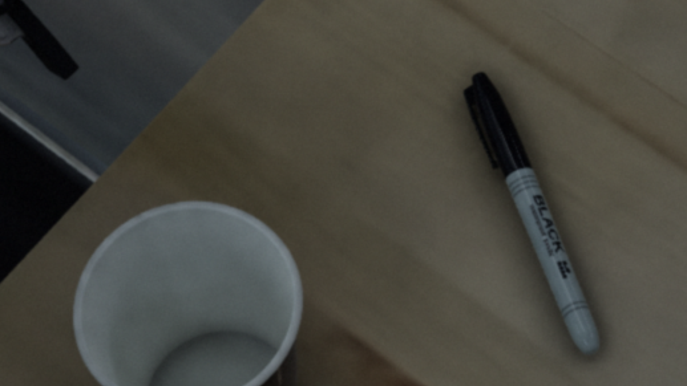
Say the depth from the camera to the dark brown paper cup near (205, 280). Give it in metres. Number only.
1.31

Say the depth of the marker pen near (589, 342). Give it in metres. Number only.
1.33

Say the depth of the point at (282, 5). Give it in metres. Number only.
1.42

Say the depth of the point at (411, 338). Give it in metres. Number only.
1.35

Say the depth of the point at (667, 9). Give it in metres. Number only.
1.40

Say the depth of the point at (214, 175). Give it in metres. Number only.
1.39

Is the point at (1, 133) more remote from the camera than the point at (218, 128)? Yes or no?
yes

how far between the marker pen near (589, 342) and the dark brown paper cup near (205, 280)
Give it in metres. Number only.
0.16

